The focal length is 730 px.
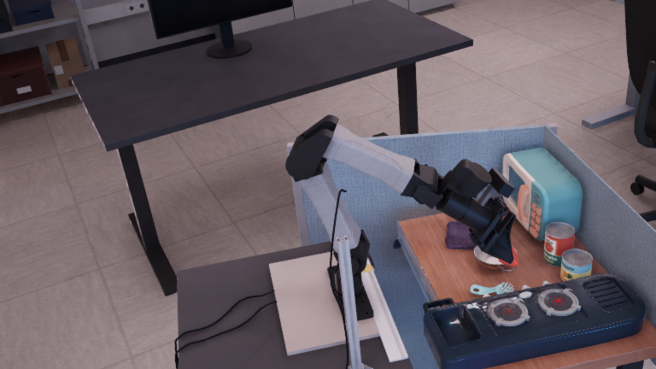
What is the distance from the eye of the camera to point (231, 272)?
1813mm

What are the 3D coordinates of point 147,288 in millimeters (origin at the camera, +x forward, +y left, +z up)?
(2956, 732, -421)

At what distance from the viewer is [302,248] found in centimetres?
187.2

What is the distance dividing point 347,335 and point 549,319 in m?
0.424

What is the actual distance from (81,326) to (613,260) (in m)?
1.994

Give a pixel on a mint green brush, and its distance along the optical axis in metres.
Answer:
(499, 289), 1.621 metres

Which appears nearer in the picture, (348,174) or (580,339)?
(580,339)

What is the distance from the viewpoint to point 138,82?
2.910 m

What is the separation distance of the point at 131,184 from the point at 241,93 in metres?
0.623

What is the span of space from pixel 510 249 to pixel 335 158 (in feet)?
1.378

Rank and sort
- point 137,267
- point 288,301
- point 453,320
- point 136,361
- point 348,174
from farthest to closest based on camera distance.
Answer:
point 137,267 → point 136,361 → point 348,174 → point 288,301 → point 453,320

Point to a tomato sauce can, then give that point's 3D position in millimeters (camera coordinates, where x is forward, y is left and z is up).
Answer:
[553,254], at (1689, -521, -161)

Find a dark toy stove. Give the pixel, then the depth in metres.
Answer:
(518,321), 1.489 metres

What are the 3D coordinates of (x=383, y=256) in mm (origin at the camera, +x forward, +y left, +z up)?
(2108, -162, -209)

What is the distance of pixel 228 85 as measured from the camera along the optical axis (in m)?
2.789

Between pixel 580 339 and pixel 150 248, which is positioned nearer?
pixel 580 339

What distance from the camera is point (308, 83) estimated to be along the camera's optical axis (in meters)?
2.734

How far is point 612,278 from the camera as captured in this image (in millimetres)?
1579

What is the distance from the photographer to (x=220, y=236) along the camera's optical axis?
3223 mm

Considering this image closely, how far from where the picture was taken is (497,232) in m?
1.504
